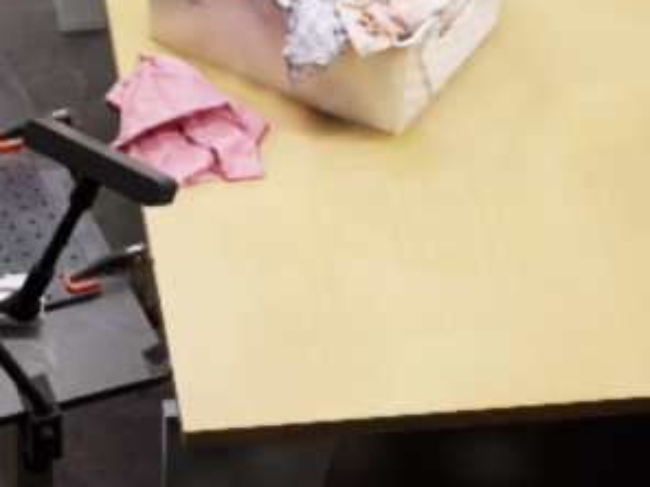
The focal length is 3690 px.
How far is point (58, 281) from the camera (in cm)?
433.5
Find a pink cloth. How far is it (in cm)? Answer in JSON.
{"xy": [178, 139], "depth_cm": 449.9}
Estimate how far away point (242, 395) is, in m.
4.200
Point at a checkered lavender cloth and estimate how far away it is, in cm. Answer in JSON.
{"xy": [312, 36], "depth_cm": 443.6}
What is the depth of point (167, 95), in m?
4.481
